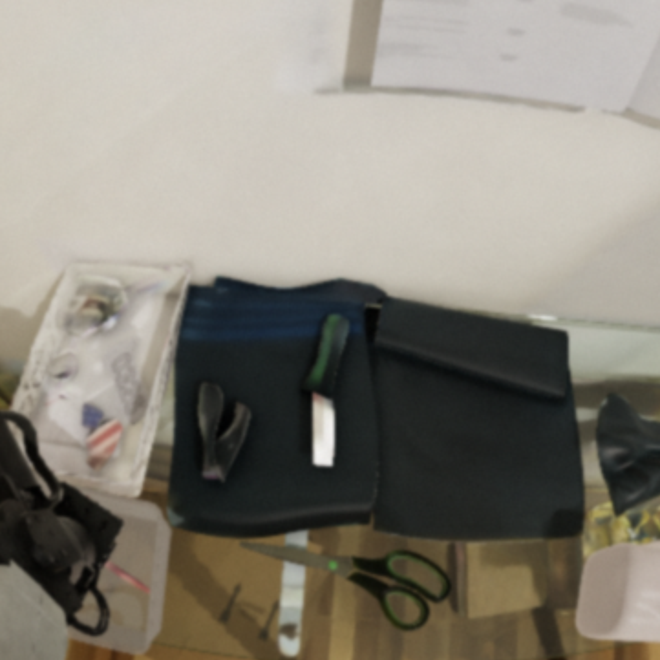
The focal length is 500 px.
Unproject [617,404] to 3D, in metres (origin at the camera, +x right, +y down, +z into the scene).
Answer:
(0.342, 0.090, 0.530)

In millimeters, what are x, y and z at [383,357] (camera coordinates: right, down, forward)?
(58, 30, 553)

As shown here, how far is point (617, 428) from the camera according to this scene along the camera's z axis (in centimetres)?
49.8

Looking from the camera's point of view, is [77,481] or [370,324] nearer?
[77,481]

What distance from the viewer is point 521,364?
53.2 centimetres

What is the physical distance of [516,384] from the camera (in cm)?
52.9

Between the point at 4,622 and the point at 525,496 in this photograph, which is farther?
the point at 525,496

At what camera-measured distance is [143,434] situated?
17.93 inches

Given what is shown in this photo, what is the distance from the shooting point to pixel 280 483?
463mm

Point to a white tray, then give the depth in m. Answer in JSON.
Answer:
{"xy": [150, 319], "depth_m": 0.573}

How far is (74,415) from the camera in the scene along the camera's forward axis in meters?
0.51

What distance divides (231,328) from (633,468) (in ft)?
1.57

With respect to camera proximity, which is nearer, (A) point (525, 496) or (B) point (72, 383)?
(A) point (525, 496)

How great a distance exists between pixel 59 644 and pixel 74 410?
0.38 m

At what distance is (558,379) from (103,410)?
504mm

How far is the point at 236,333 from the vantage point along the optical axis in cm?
54.7

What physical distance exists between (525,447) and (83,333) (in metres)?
0.52

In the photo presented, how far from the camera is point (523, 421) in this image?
1.717ft
